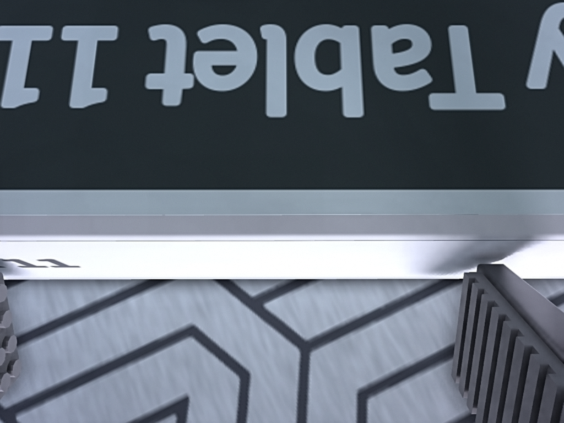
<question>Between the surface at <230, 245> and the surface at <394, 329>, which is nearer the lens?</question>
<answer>The surface at <230, 245></answer>
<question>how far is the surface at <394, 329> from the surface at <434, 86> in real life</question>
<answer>5 cm</answer>
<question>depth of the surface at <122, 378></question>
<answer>11 cm</answer>
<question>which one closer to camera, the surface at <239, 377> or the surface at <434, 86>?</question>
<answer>The surface at <434, 86></answer>
